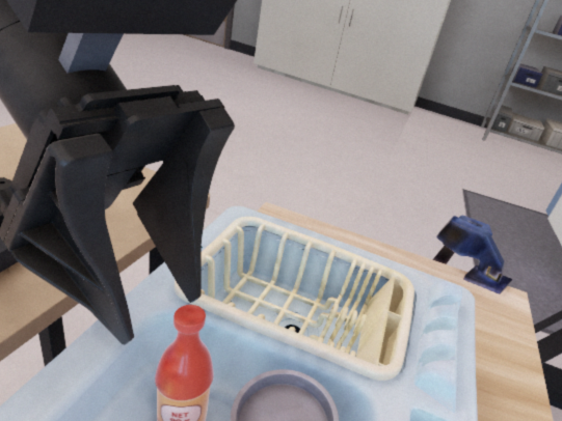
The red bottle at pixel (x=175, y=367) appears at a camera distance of 25 cm.
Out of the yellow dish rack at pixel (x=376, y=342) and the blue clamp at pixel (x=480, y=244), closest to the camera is the yellow dish rack.
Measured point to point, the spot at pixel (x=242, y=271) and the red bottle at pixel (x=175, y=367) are 19 cm apart.
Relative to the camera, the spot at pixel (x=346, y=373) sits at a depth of 29 cm.
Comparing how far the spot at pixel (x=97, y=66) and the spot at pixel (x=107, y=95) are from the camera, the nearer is the spot at pixel (x=107, y=95).
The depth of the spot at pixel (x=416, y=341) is 33 cm.
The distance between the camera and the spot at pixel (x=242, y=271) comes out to 43 cm.
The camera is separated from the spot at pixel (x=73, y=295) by 24 cm.
